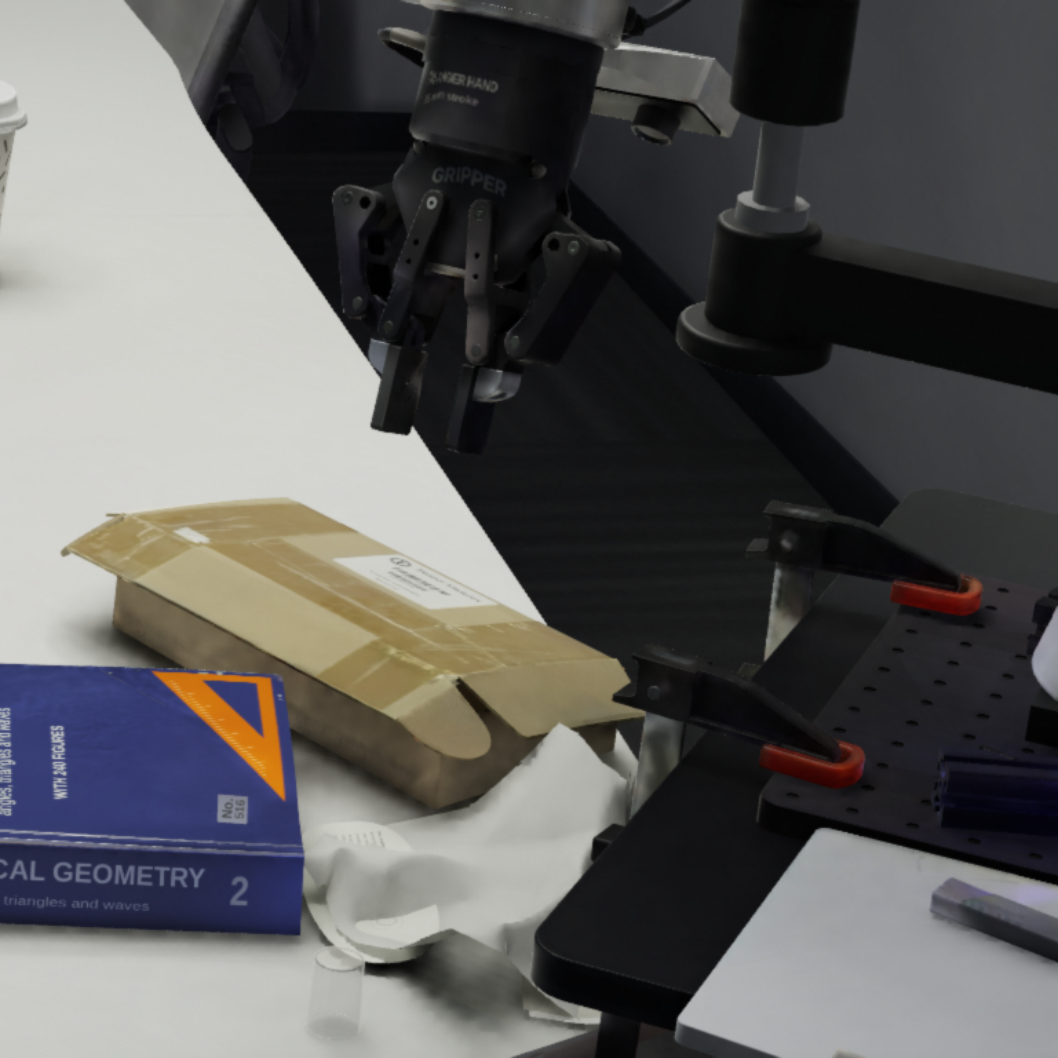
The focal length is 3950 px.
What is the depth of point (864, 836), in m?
1.59
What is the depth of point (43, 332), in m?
2.49
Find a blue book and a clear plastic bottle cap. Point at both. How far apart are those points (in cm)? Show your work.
Blue book: pixel (116, 849), depth ≈ 175.8 cm
Clear plastic bottle cap: pixel (334, 1007), depth ≈ 169.1 cm
Gap in the image plane ≈ 11.6 cm
Depth gap = 175.8 - 169.1 = 6.7 cm
Total distance = √(gap in the image plane² + depth gap²) = √(11.6² + 6.7²) = 13.4 cm
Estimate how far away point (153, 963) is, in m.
1.75
